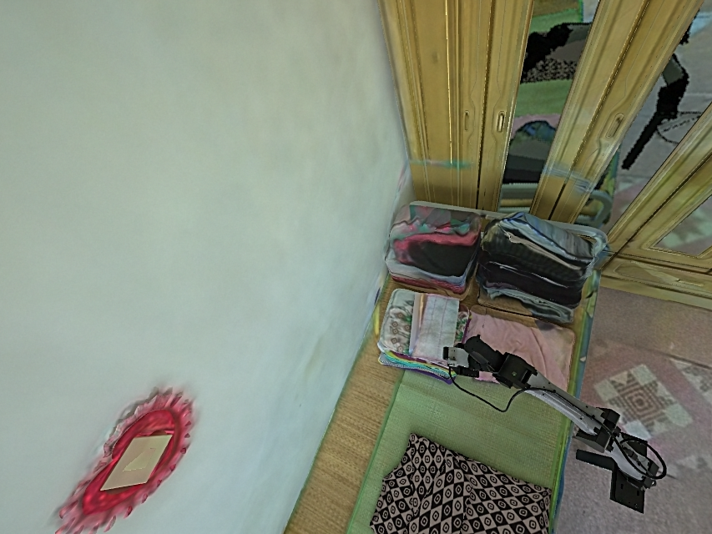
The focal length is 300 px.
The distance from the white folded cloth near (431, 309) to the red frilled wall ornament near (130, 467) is 98 cm.
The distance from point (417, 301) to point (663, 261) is 107 cm.
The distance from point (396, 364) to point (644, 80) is 114 cm.
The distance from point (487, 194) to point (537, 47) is 63 cm.
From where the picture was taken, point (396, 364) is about 126 cm away.
